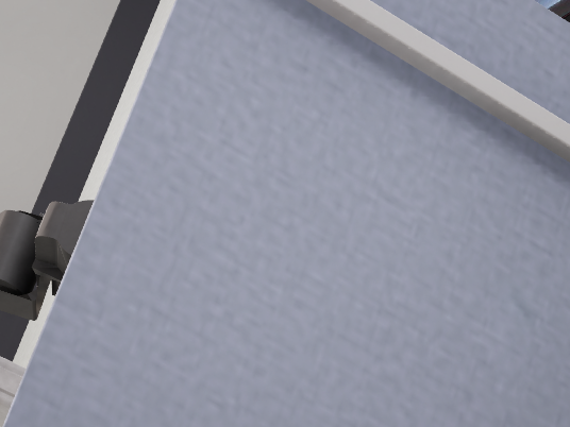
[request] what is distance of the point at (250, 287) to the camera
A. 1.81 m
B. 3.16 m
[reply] A.
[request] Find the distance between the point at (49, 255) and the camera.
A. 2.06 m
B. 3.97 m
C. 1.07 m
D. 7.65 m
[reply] A.
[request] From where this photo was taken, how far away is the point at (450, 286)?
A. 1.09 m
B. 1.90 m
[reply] B.
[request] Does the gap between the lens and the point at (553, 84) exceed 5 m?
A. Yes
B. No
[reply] B.
